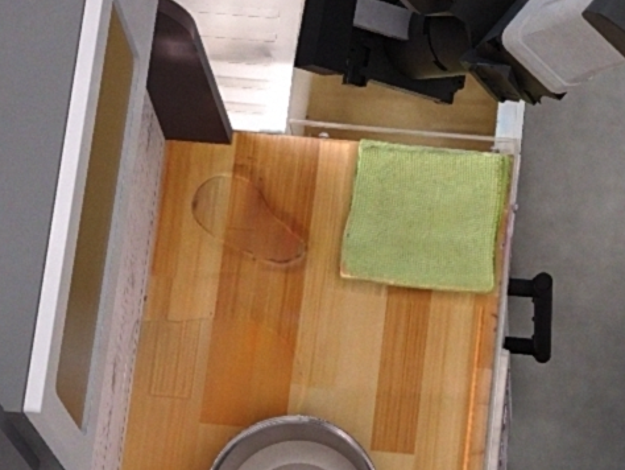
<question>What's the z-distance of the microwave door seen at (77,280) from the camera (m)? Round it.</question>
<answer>1.4 metres</answer>
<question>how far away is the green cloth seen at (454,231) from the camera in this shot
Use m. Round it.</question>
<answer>1.8 metres</answer>
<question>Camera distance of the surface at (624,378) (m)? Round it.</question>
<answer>2.3 metres</answer>
